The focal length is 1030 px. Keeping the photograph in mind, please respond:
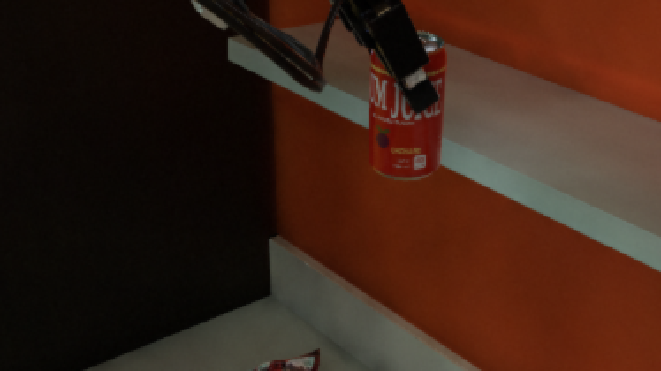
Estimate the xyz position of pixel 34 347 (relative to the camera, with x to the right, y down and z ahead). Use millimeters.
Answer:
(-398, 217, 1383)

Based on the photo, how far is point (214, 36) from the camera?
1.386 meters

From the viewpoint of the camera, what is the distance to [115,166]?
136.3 centimetres

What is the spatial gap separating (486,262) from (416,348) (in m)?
0.197

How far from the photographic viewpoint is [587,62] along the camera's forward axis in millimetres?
999

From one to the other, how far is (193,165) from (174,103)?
0.101 m

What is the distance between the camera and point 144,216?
1.418 m

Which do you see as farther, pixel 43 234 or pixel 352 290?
pixel 352 290

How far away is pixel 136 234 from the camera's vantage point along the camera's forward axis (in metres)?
1.422

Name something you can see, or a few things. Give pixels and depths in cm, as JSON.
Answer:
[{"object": "juice can", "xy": [391, 129], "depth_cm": 77.2}]

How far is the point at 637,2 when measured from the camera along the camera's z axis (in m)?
0.934

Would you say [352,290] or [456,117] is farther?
[352,290]

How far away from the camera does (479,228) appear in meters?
1.197

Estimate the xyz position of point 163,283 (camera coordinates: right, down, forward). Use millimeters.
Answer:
(-240, 141, 1481)

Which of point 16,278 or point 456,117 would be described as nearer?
point 456,117

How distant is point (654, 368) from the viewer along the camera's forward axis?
1.040 metres

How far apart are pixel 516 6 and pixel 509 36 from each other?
34mm

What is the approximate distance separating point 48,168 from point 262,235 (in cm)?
37.9
